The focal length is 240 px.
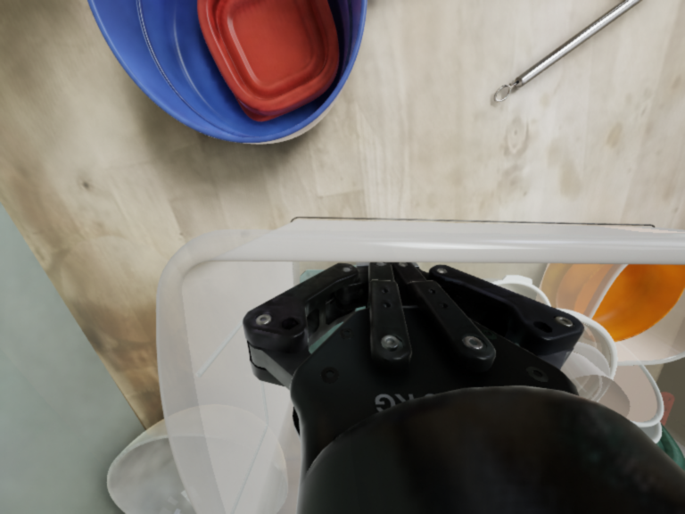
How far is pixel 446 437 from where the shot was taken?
34 millimetres

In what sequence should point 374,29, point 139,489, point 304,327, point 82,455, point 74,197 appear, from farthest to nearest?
point 139,489, point 82,455, point 74,197, point 374,29, point 304,327

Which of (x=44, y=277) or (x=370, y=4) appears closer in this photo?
(x=370, y=4)

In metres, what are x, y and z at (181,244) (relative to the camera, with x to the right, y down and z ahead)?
(-0.119, -0.010, 0.178)

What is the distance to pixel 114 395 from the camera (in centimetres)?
21.8

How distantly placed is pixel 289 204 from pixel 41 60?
0.510 feet

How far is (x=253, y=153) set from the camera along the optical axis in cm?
16.0

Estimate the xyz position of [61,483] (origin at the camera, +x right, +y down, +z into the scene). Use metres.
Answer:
(-0.203, 0.163, 0.174)

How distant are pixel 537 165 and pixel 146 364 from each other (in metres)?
0.356

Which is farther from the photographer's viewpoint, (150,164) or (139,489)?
(139,489)

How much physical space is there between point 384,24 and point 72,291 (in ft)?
0.941

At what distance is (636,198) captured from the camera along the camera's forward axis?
18.7cm

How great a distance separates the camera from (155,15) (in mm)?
120

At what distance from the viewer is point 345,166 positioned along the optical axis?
16.6 cm

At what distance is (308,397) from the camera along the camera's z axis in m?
0.063

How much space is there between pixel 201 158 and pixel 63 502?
10.41 inches

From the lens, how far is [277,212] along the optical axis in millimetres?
174
